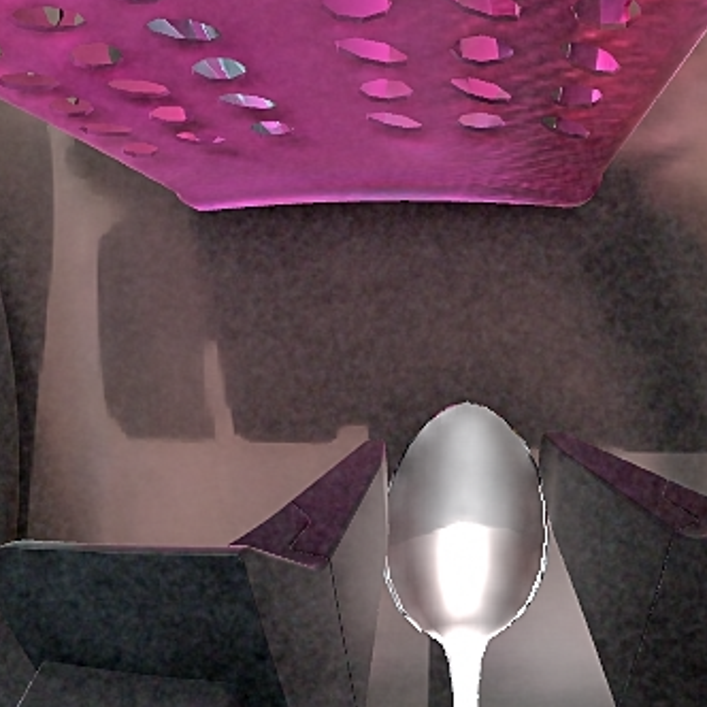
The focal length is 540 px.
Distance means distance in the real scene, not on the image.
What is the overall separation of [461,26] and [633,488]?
0.073 meters

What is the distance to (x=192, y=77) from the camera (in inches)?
3.40

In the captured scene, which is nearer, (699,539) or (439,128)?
(699,539)

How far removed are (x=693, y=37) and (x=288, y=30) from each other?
6.1 cm

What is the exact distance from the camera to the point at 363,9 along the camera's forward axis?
0.117 meters

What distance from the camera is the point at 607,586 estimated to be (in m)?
0.072

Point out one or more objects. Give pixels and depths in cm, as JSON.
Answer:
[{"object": "steel spoon", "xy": [441, 522], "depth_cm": 11.2}]

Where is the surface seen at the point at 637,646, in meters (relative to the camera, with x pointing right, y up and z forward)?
(0.040, -0.041, 0.061)

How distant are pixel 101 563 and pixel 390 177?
0.404 feet

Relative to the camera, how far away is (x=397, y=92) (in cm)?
15.4

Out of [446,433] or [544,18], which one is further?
[446,433]

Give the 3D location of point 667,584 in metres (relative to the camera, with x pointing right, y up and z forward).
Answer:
(0.039, -0.028, 0.055)

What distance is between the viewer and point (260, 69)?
85 millimetres

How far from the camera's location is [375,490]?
87 mm

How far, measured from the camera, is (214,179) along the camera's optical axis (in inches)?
5.62

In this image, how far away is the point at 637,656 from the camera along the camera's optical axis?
61mm

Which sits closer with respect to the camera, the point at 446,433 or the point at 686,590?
the point at 686,590

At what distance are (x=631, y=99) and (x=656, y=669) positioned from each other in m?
0.094
